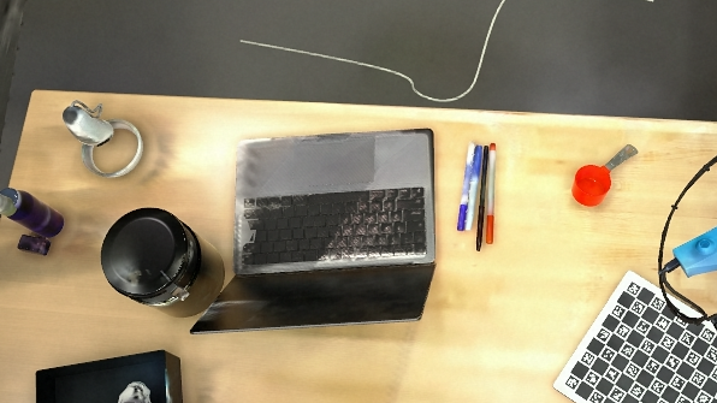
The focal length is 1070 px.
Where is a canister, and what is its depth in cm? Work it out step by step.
Pixel: (160, 254)
Edge pixels: (143, 304), (183, 222)
Size in the image = sqrt((183 - 143)^2 + (304 - 222)^2) = 91 px
Real size ≈ 13.2 cm
Distance from the camera = focal length * real size / size in the image = 1070 * 13.2 / 91 = 155.2 cm
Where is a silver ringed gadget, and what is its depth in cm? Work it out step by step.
Pixel: (95, 135)
Edge pixels: (93, 110), (124, 174)
Size in the image = sqrt((124 - 93)^2 + (174 - 110)^2) = 71 px
Real size ≈ 10.9 cm
Distance from the camera = focal length * real size / size in the image = 1070 * 10.9 / 71 = 164.3 cm
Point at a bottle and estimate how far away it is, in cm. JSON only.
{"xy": [40, 218], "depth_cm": 159.5}
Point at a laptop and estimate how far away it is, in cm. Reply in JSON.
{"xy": [369, 255], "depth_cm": 157.1}
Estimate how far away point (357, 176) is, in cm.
161.7
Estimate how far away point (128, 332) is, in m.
1.59
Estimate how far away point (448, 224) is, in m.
1.59
